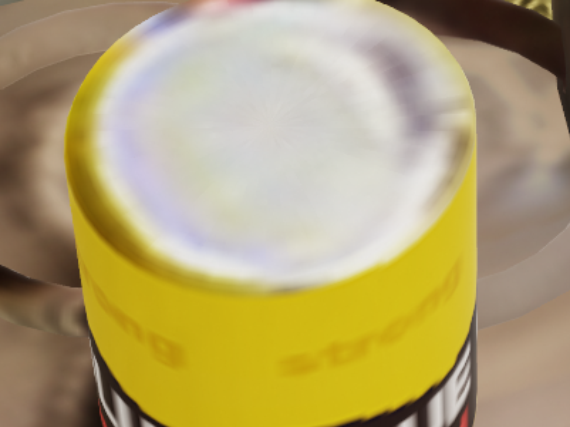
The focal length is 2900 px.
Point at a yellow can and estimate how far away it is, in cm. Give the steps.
Pixel: (246, 266)
Opposite edges: (81, 275), (475, 272)
Size in the image = sqrt((475 - 81)^2 + (275 - 272)^2) = 394 px
Actual size ≈ 8.3 cm
Distance = focal length * actual size / size in the image = 2900 * 8.3 / 394 = 61.1 cm
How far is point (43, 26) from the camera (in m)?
0.74
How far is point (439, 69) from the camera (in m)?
0.61
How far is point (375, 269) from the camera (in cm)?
58.4
